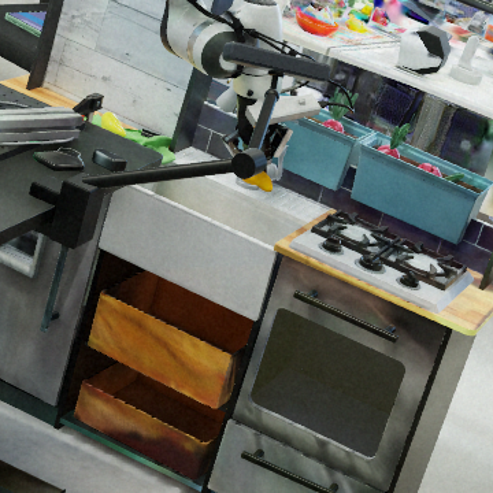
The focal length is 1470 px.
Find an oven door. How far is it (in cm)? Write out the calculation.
Pixel: (362, 377)
Opposite edges: (257, 339), (417, 409)
Span in the image = sqrt((417 - 257)^2 + (409 - 339)^2) = 175 px
True span: about 33.1 cm
Distance = focal length * true span / span in the image = 1470 * 33.1 / 175 = 278.0 cm
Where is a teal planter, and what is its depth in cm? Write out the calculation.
Pixel: (410, 204)
Opposite edges: (358, 163), (477, 214)
Span in the image = sqrt((477 - 358)^2 + (214 - 163)^2) = 129 px
True span: about 25.1 cm
Distance = focal length * true span / span in the image = 1470 * 25.1 / 129 = 286.0 cm
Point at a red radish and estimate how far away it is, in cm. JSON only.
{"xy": [396, 138], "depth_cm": 283.1}
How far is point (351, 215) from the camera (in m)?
2.831
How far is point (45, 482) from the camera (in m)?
2.683
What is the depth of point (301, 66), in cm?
232.8
